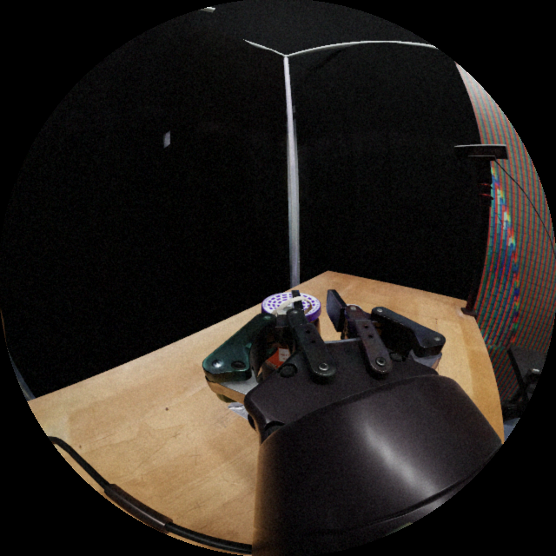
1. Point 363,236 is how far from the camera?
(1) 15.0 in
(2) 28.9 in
2
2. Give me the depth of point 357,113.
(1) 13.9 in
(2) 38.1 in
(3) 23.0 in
3
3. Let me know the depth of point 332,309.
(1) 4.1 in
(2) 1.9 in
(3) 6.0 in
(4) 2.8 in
3
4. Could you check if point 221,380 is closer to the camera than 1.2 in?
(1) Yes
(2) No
2
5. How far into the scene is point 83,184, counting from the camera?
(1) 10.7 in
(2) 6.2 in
1
